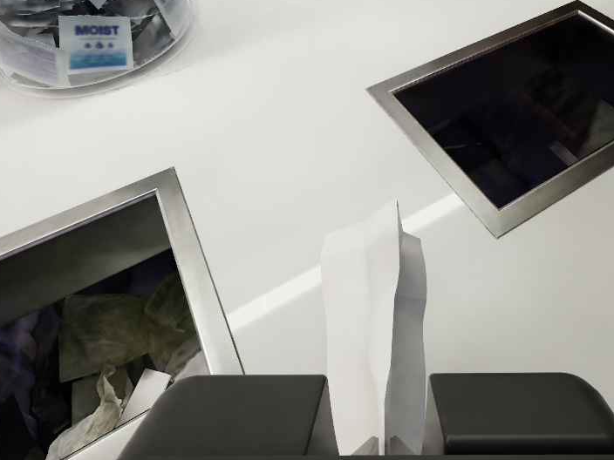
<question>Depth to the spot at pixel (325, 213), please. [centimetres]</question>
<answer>29.6</answer>
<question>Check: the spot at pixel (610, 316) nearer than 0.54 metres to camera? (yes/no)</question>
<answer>Yes</answer>
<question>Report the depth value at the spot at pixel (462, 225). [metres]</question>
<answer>0.270</answer>
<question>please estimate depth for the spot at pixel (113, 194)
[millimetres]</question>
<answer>339</answer>
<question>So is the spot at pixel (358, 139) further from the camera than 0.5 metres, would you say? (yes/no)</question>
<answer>No</answer>
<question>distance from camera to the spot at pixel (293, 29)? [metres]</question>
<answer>0.418</answer>
